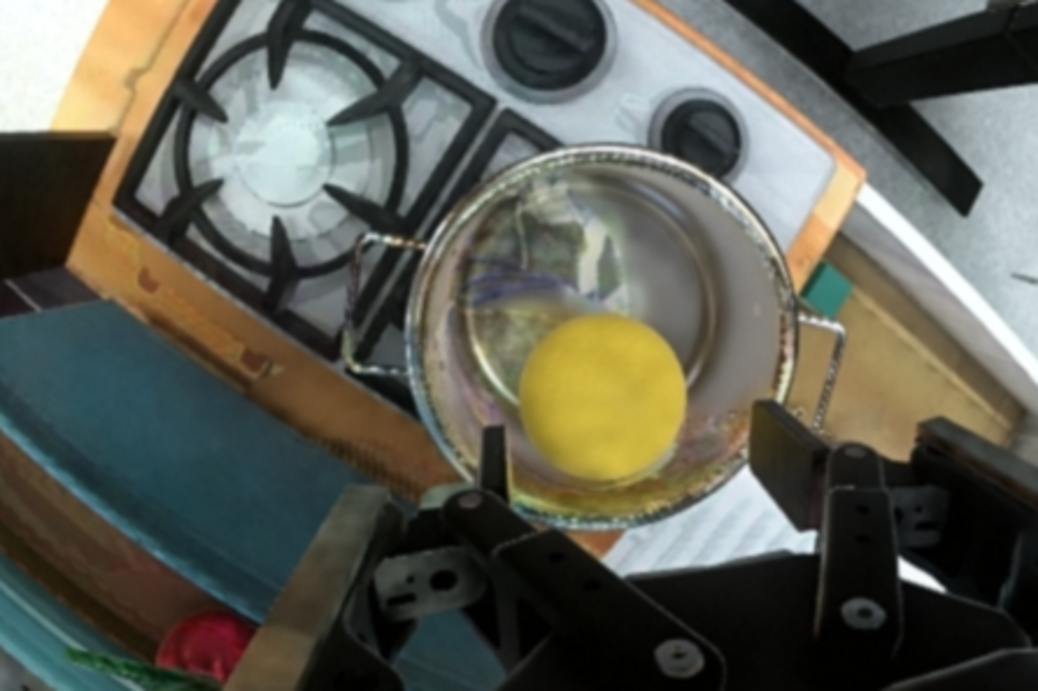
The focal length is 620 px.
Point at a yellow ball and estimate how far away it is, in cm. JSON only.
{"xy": [585, 422], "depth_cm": 19.3}
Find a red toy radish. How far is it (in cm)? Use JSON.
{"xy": [205, 645], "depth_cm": 14.2}
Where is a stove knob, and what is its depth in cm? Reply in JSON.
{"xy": [543, 40], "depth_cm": 24.2}
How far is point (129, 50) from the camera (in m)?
0.263
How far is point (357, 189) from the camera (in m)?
0.261
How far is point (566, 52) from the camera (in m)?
0.243
